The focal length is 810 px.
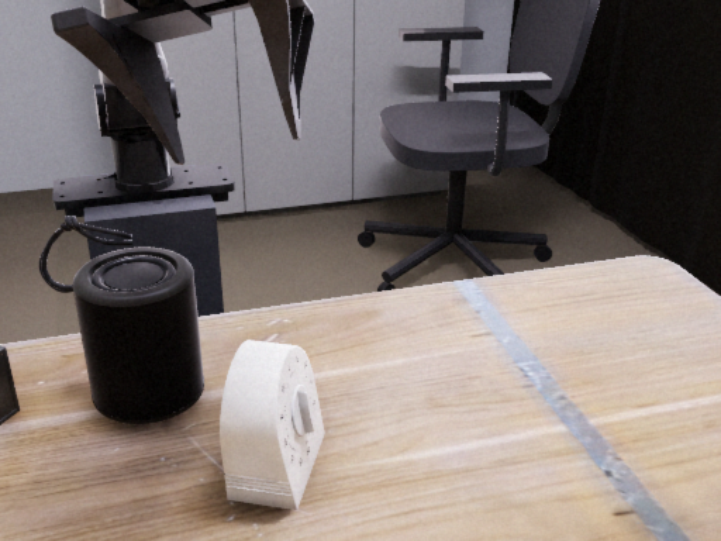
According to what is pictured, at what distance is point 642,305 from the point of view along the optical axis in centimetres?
72.3

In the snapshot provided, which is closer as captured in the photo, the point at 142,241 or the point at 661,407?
the point at 661,407

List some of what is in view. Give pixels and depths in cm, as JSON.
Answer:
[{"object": "white arched block", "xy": [265, 474], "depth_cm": 48.7}, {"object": "black speaker", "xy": [142, 293], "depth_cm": 52.5}]

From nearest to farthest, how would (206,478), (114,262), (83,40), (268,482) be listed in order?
1. (83,40)
2. (268,482)
3. (206,478)
4. (114,262)

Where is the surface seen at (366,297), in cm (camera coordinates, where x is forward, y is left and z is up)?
(72.9, -0.6, -2.5)

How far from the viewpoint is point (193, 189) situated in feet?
3.03

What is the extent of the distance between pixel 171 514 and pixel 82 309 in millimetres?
146

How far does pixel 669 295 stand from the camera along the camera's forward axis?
74.0 cm

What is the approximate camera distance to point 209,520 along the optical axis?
490 mm

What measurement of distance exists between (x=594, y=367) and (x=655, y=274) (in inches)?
7.24

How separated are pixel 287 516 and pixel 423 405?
5.61 inches

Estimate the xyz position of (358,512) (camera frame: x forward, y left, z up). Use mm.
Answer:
(497, 1, -148)

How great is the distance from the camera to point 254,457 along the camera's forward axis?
481 millimetres

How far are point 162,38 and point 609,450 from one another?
39.9 centimetres

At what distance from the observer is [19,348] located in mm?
650

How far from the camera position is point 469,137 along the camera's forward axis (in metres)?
2.32

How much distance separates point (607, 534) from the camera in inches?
19.04

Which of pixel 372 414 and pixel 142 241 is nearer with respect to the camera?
pixel 372 414
